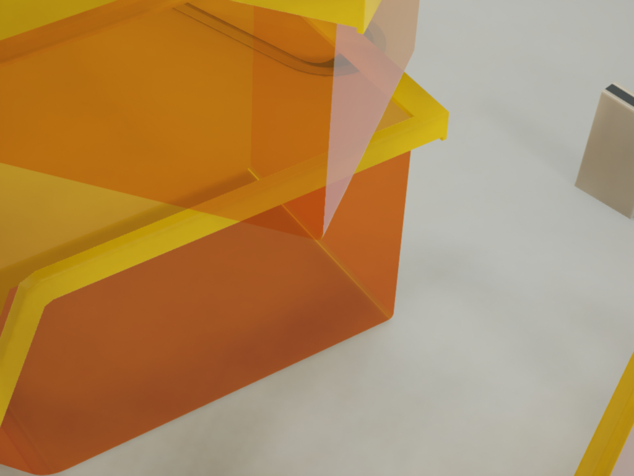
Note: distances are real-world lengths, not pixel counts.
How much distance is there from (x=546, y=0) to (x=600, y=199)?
17.8cm

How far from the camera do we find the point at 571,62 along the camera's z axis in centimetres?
99.0

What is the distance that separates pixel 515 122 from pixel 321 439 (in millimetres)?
251

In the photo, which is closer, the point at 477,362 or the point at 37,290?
the point at 37,290

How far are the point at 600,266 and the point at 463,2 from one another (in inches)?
9.03

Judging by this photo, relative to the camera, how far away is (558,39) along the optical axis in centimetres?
100.5

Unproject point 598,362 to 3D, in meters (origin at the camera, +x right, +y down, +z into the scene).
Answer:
(0.132, 0.059, 0.819)

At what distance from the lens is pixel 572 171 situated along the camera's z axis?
920 millimetres

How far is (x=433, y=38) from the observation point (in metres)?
1.003

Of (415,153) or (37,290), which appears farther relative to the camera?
(415,153)

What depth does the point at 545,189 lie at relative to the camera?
0.909 metres

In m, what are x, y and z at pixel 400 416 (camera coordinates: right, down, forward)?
(0.038, 0.081, 0.792)

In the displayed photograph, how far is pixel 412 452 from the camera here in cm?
77.7

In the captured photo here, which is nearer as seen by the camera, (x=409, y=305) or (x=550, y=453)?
(x=550, y=453)

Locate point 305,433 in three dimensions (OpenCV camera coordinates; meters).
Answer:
(-0.005, 0.088, 0.783)

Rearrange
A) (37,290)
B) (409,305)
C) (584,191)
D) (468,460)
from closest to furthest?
(37,290)
(468,460)
(409,305)
(584,191)

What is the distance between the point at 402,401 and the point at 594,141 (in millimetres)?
186

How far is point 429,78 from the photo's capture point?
3.202 feet

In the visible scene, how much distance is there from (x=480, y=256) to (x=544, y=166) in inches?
3.16

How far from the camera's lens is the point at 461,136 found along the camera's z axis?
36.98 inches

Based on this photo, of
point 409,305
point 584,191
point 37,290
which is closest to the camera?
point 37,290

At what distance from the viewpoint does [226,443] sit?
778 millimetres

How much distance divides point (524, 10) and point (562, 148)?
0.126 metres
